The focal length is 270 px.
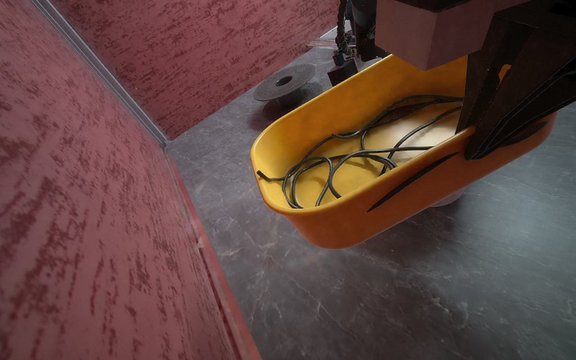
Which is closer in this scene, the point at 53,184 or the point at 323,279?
the point at 53,184

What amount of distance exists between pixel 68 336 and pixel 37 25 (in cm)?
69.8

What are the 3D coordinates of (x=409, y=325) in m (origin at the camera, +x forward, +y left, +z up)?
(0.290, -0.133, -0.160)

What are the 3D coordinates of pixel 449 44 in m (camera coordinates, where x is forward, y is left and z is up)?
(0.091, -0.055, 0.046)

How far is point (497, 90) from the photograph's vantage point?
138 mm

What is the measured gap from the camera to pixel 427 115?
29.1cm

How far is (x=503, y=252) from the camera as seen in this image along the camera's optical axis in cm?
30.5

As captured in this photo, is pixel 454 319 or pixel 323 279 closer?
pixel 454 319

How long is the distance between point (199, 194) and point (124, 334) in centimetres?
46.8

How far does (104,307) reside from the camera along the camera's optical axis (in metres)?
0.193

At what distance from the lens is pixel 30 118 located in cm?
26.7

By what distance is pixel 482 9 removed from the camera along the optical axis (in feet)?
0.283

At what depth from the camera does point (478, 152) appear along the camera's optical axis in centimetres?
17.0

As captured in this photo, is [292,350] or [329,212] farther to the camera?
[292,350]

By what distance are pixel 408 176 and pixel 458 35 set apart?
0.096 m

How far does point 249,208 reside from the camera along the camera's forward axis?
1.760 ft

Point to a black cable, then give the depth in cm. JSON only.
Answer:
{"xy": [328, 183], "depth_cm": 21.9}
